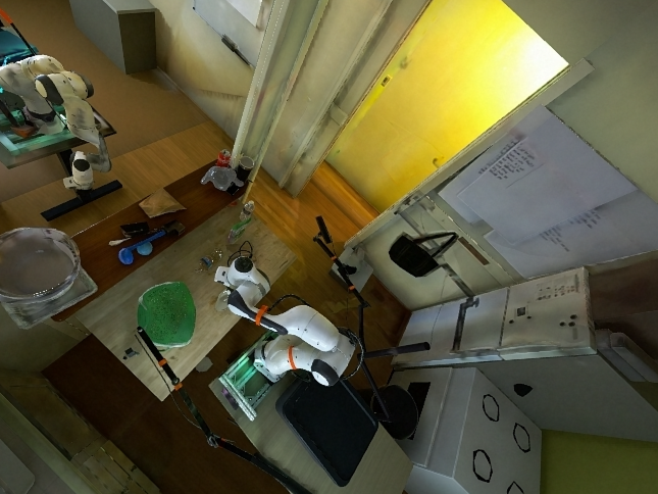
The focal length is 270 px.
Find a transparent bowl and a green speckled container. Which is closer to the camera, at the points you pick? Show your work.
Transparent bowl: pixel (1, 269), depth ≈ 92.0 cm
Green speckled container: pixel (147, 314), depth ≈ 109.3 cm
Comparison: 92.0 < 109.3
Answer: transparent bowl
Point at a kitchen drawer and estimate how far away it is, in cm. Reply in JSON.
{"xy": [98, 455], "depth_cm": 134.3}
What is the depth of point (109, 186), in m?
2.33
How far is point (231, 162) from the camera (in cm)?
166.0
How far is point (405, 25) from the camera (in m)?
1.67
